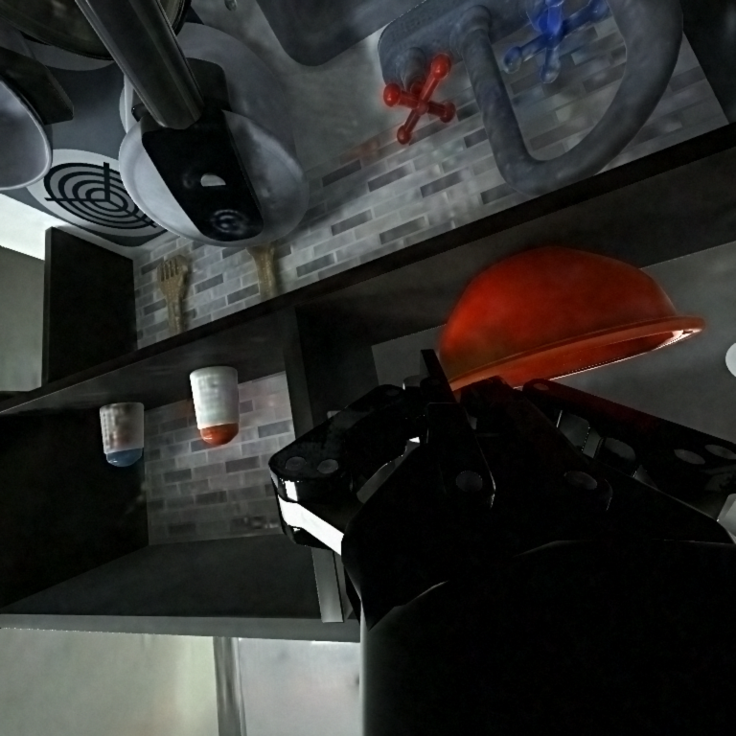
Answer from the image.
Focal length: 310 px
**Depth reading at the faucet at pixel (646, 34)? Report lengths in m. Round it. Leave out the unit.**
0.13

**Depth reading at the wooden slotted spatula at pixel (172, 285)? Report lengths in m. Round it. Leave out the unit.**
0.37

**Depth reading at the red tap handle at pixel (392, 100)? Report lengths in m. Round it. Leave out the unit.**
0.21

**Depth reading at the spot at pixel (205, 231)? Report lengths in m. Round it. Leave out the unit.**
0.24

